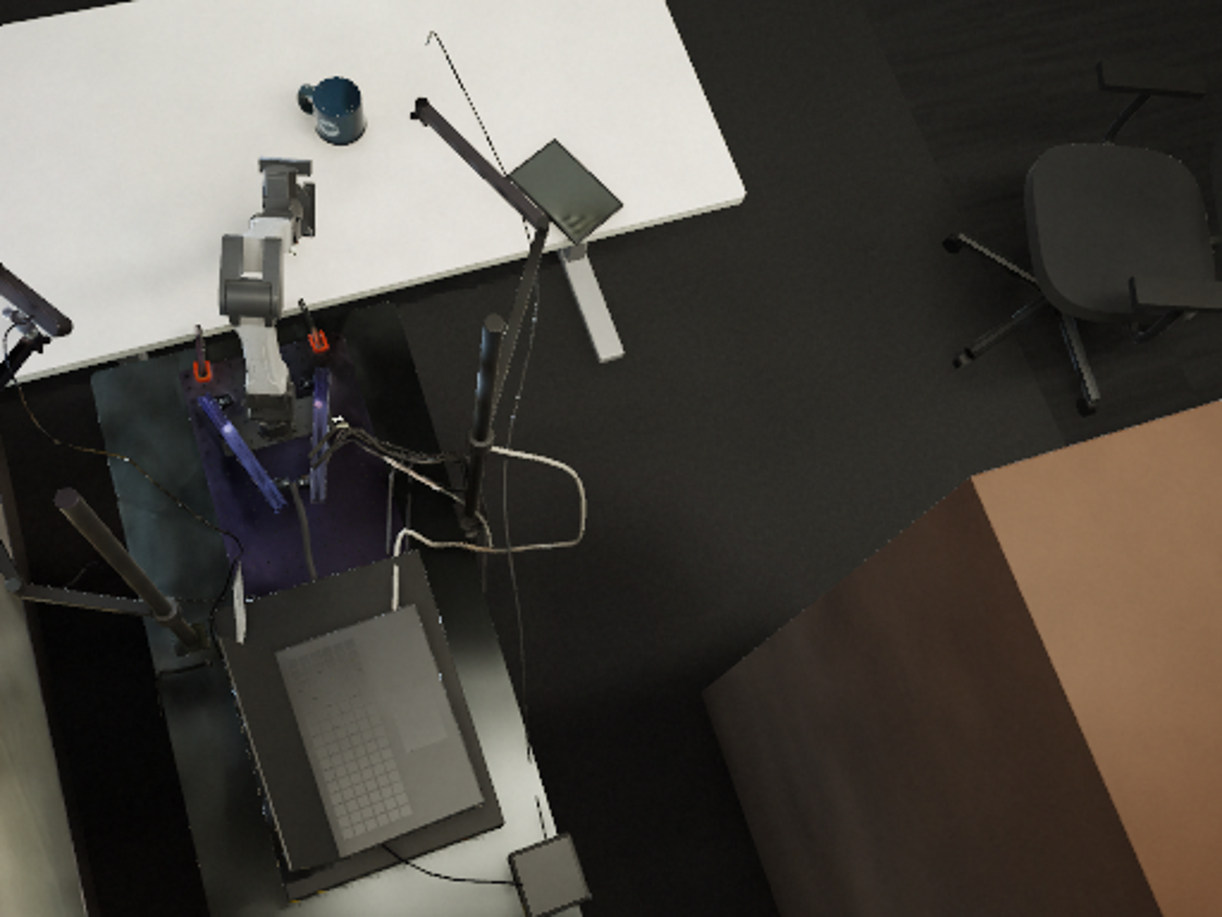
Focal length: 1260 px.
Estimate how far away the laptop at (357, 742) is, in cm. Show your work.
Actual size ≈ 34.8 cm
Edge pixels: (324, 635), (388, 842)
Size in the image = √((388 − 324)² + (842 − 635)²) = 217 px
Distance = focal length × actual size / size in the image = 1260 × 34.8 / 217 = 202.1 cm
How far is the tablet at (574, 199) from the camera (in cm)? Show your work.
Actual size ≈ 20.5 cm
Edge pixels: (530, 157), (601, 225)
Size in the image = √((601 − 530)² + (225 − 157)²) = 98 px
Distance = focal length × actual size / size in the image = 1260 × 20.5 / 98 = 263.6 cm
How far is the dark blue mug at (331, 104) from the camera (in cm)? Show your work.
Actual size ≈ 13.0 cm
Edge pixels: (324, 79), (342, 145)
Size in the image = √((342 − 324)² + (145 − 79)²) = 68 px
Distance = focal length × actual size / size in the image = 1260 × 13.0 / 68 = 240.9 cm
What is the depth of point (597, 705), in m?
3.058
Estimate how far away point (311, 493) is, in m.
2.224
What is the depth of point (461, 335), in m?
3.335
